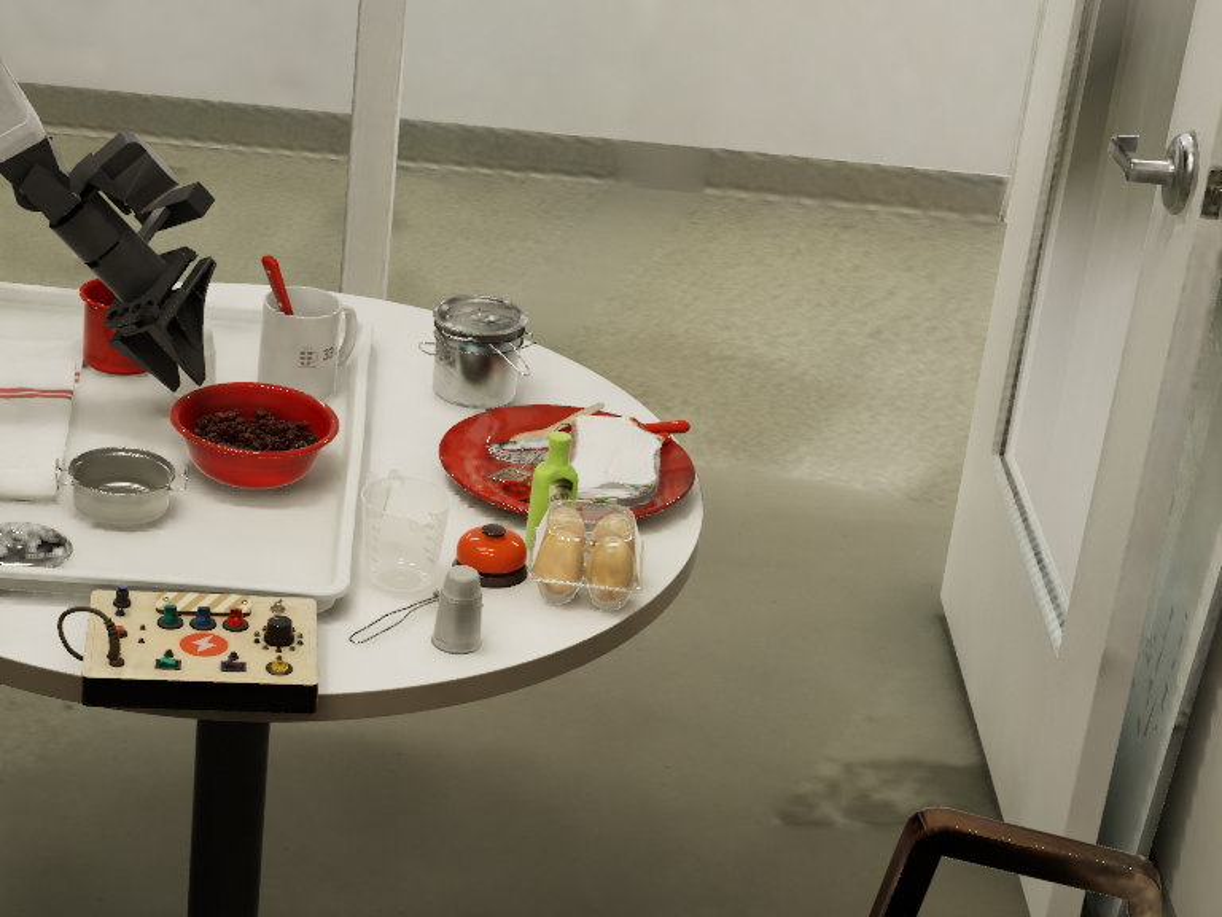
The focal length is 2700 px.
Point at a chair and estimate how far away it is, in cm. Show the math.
Location: (915, 868)
Edges: (889, 862), (1150, 862)
Apparent size = 1150 - 889 = 261 px
Real size ≈ 23.6 cm
Depth = focal length × real size / apparent size = 2700 × 23.6 / 261 = 244.1 cm
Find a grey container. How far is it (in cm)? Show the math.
Location: (463, 586)
Edges: (456, 565), (456, 654)
Apparent size = 654 - 565 = 89 px
Real size ≈ 7.8 cm
Depth = focal length × real size / apparent size = 2700 × 7.8 / 89 = 236.6 cm
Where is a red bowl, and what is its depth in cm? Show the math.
Location: (315, 413)
Edges: (181, 435), (336, 435)
Apparent size = 336 - 181 = 155 px
Real size ≈ 14.9 cm
Depth = focal length × real size / apparent size = 2700 × 14.9 / 155 = 259.5 cm
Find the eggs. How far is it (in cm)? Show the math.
Location: (607, 567)
Edges: (530, 548), (644, 560)
Apparent size = √((644 - 530)² + (560 - 548)²) = 115 px
Real size ≈ 10.6 cm
Depth = focal length × real size / apparent size = 2700 × 10.6 / 115 = 248.9 cm
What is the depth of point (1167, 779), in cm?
319.1
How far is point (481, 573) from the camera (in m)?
2.483
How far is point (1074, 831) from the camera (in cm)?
325.3
